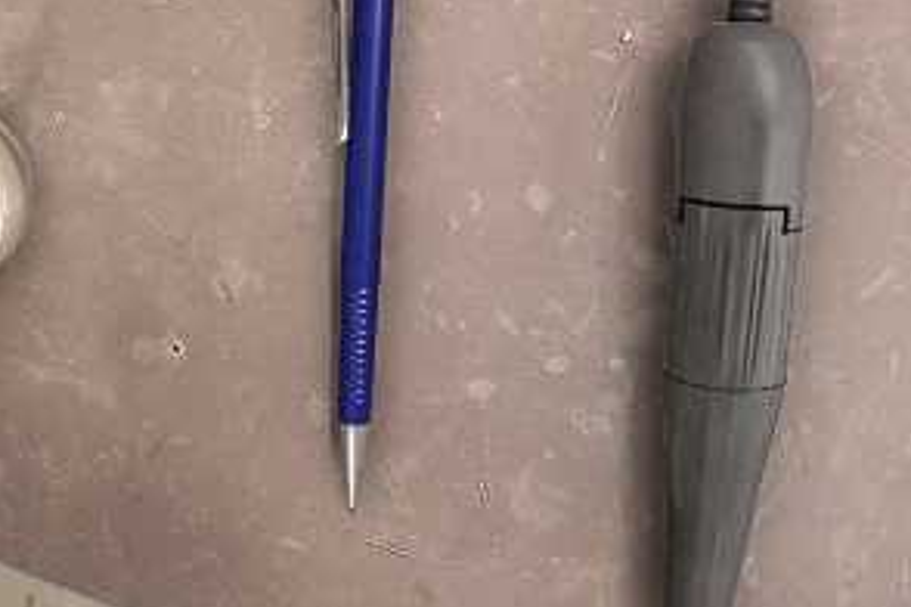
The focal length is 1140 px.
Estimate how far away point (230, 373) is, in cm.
26.5
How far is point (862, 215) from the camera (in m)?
0.263
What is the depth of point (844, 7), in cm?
25.5
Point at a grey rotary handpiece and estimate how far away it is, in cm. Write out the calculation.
Position in the image: (704, 506)
Endpoints: (663, 349), (786, 360)
Span in pixels = √((786 − 663)² + (360 − 349)²) = 123 px
Actual span ≈ 2.8 cm
Distance from the camera = focal length × actual span / span in pixels = 1140 × 2.8 / 123 = 26.0 cm
